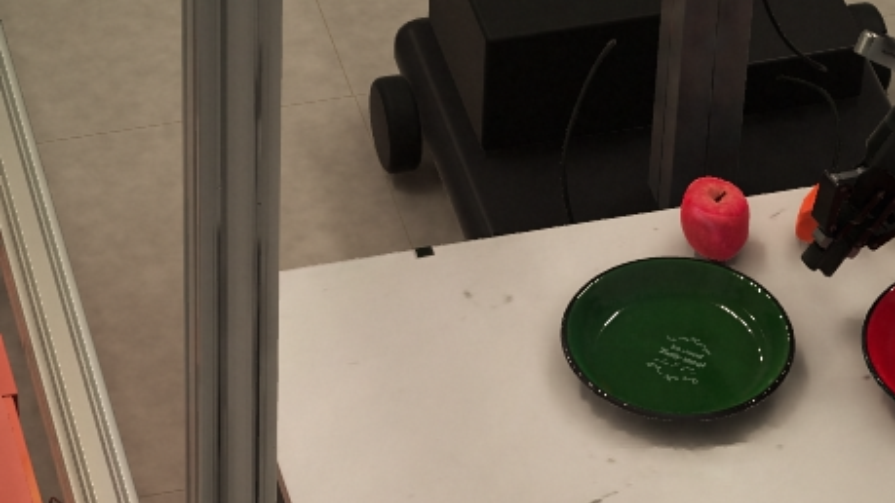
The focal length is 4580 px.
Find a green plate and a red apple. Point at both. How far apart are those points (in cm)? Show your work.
Green plate: at (628, 324), depth ≈ 444.3 cm
Red apple: at (702, 217), depth ≈ 447.5 cm
Gap in the image plane ≈ 12.8 cm
Depth gap = 447.5 - 444.3 = 3.2 cm
Straight-line distance = √(gap in the image plane² + depth gap²) = √(12.8² + 3.2²) = 13.2 cm
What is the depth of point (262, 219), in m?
3.323
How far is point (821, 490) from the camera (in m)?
4.299
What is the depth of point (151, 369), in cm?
514.2
